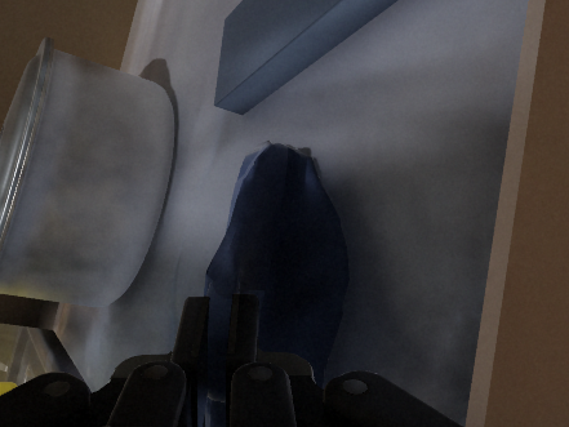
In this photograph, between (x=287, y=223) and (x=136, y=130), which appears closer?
(x=287, y=223)

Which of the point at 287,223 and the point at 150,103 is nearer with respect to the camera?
the point at 287,223

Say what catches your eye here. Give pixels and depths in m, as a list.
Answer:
- blue-grey whetstone (299,19): 0.212 m
- metal pot (99,182): 0.324 m

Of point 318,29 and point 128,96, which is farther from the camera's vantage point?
point 128,96

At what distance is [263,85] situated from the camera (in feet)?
0.817

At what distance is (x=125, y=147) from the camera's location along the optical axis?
33.3 cm

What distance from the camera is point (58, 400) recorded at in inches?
4.28

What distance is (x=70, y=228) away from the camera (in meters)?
0.323

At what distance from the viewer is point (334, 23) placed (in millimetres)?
203

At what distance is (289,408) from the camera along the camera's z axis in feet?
0.360

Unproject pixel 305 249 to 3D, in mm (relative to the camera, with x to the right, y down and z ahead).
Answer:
(7, 12, 195)

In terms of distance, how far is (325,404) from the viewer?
0.114m

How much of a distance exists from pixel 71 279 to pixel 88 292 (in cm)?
1.8

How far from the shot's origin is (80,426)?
0.363 feet

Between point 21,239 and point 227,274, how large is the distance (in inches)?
7.88

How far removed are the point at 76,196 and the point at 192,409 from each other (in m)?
0.219

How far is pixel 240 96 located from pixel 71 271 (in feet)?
0.525

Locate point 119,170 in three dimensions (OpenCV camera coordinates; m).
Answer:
(-0.097, -0.025, 0.329)
